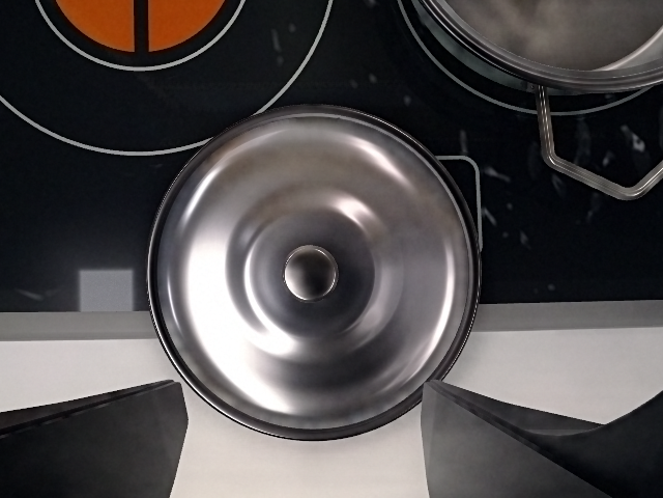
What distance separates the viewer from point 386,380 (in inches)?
6.90

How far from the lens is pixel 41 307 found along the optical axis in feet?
0.61

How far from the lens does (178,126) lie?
0.606 ft

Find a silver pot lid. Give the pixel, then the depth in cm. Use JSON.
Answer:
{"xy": [345, 273], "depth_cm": 17.3}

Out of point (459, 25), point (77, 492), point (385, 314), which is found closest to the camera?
point (77, 492)

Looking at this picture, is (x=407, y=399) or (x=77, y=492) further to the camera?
(x=407, y=399)

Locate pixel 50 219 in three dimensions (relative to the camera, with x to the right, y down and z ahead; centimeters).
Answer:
(-7.6, -0.8, 18.5)

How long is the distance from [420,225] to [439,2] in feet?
0.18

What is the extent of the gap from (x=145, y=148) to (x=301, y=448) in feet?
0.30

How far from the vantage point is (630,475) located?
42mm

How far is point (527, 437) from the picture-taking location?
64 millimetres

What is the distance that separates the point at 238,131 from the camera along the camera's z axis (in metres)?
0.18

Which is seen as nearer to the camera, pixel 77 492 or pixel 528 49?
pixel 77 492

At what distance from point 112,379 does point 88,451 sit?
10.7cm

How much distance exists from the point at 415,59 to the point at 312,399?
9.5cm

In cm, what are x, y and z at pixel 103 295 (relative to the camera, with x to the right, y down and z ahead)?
(-6.2, 1.3, 18.5)

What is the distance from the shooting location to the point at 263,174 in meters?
0.18

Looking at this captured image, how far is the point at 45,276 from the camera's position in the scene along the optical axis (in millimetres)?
185
